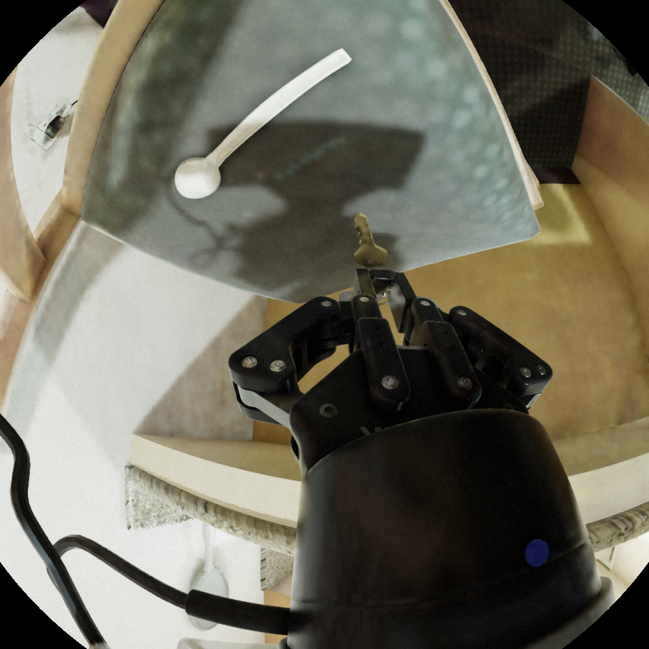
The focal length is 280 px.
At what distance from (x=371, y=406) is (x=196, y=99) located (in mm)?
192

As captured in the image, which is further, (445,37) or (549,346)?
(549,346)

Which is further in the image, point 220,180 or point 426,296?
point 426,296

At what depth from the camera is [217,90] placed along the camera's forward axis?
4.53 inches

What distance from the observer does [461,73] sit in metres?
0.100

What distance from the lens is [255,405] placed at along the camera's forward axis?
0.310 feet

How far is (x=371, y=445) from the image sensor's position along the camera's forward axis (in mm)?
49

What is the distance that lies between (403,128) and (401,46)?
0.183 ft

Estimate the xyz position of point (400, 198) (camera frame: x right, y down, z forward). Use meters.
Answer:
(0.061, -0.101, 0.202)

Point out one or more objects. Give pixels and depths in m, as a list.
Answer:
- white plastic spoon (204,179): 0.172 m

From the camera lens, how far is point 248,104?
126mm

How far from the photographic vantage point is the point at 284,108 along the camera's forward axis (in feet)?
0.424

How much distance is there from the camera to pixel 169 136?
142 mm

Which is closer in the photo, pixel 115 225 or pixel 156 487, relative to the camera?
pixel 115 225

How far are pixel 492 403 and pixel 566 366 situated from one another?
2.205 feet

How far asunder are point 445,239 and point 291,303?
0.631 metres

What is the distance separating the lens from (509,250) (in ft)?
2.092

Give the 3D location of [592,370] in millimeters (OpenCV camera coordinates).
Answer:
(661, 113, 448)
